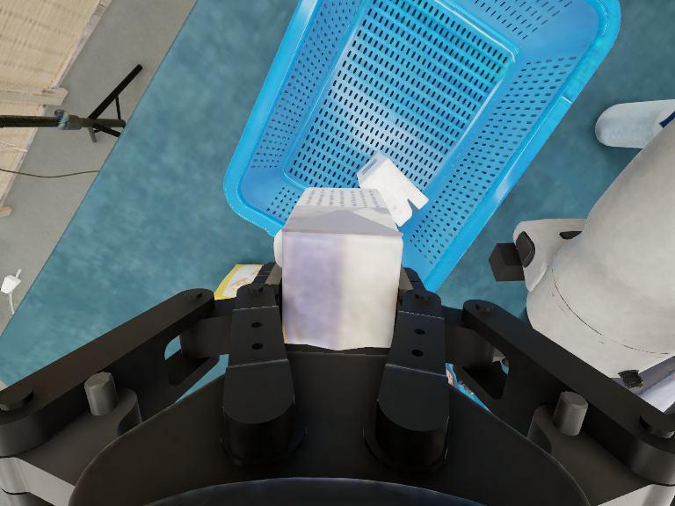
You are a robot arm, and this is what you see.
Prompt: Fingertips to the blue basket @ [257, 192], what's the distance? Give it in centimeters.
Response: 27

